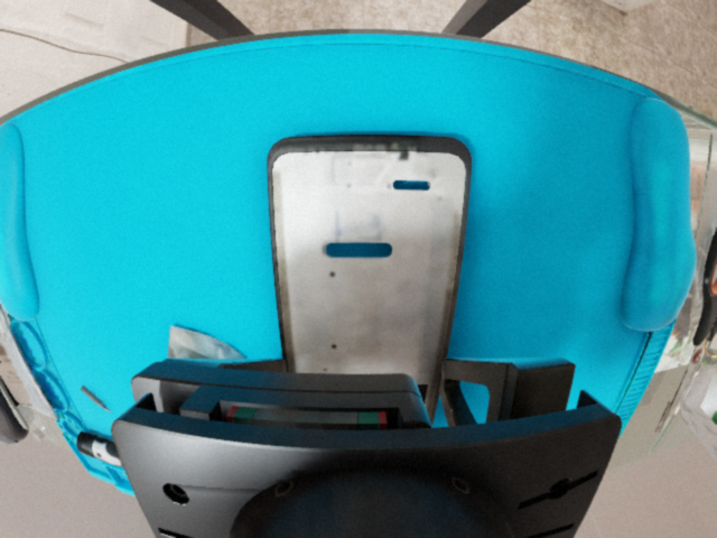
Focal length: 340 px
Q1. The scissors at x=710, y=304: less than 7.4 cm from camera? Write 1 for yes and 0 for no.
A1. 0

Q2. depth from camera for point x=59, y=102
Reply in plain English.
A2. Point x=59, y=102 appears at a camera distance of 10.5 cm.

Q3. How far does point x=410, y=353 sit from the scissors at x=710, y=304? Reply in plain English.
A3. Going straight from the scissors at x=710, y=304 to point x=410, y=353 covers 21.6 cm.

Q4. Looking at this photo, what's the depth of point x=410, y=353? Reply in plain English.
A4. Point x=410, y=353 sits 13.9 cm from the camera.

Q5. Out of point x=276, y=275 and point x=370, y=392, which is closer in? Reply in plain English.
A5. Measured from the camera, the closer of point x=276, y=275 and point x=370, y=392 is point x=370, y=392.

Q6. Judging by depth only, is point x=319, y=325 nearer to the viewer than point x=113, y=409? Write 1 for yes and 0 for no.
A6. 1

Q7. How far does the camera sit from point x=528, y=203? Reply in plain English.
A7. From where the picture was taken, point x=528, y=203 is about 12.4 cm away.

